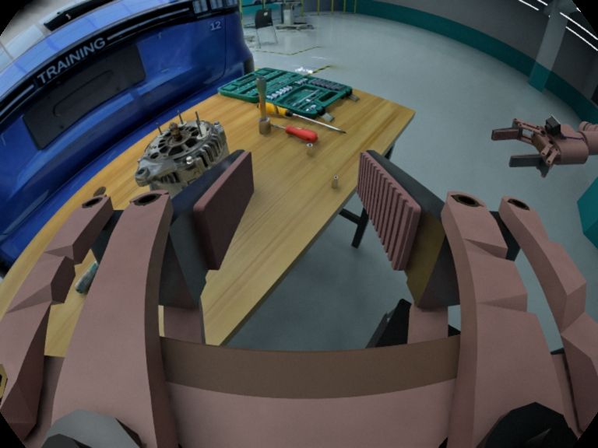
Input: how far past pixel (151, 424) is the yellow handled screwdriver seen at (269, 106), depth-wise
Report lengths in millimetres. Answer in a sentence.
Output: The yellow handled screwdriver seen at (269, 106) is 589 mm farther back.
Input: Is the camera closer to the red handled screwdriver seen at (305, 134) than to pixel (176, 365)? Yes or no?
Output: No.
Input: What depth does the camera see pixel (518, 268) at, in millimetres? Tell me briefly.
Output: About 1157 mm.
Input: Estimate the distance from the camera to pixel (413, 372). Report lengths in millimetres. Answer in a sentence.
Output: It's 18 mm away.
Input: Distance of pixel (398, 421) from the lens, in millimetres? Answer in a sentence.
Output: I'd say 14 mm.
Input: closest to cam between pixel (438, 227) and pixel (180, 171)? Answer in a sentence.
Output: It's pixel (438, 227).
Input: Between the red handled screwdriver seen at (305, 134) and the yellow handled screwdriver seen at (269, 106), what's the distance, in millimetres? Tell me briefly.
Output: Roughly 168 mm.
